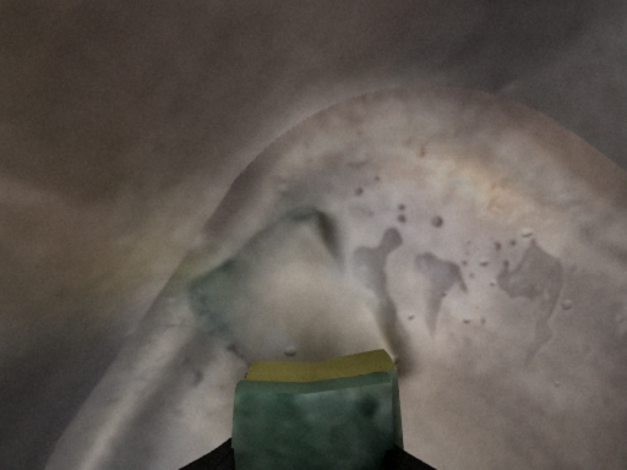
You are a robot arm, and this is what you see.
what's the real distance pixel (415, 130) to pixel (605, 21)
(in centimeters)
6.5 cm or so.

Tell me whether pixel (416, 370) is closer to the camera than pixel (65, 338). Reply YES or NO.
NO.

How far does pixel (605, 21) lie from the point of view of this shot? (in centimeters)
It's 7.5 cm away.

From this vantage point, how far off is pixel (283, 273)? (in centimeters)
Pixel (283, 273) sits about 14.3 cm away.

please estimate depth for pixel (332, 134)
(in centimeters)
The depth is 12.1 cm.

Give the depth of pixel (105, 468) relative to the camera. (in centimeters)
The depth is 13.4 cm.

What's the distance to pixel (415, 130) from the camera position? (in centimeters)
Depth: 12.7 cm.

